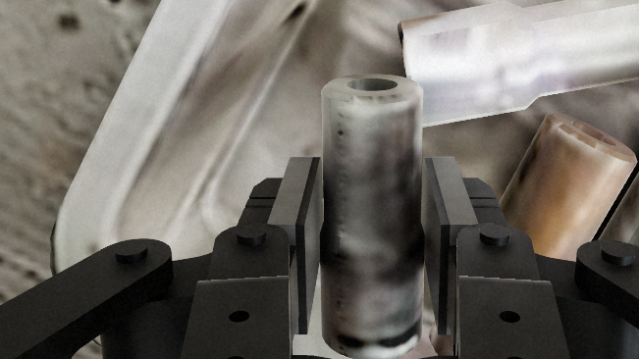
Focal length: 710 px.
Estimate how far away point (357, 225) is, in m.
0.14
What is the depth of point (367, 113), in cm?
13.6
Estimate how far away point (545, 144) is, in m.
0.17
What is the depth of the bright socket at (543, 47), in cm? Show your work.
Real span ~ 2.1 cm
Endpoints: (536, 6), (552, 94)
Apparent span = sqrt((552 - 536)**2 + (94 - 6)**2) = 89 px
Depth = focal length * real span / apparent span = 710 * 2.1 / 89 = 16.8 cm
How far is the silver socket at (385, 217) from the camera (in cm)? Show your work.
Real span ~ 2.0 cm
Endpoints: (323, 217), (421, 217)
Apparent span = 421 - 323 = 98 px
Depth = focal length * real span / apparent span = 710 * 2.0 / 98 = 14.5 cm
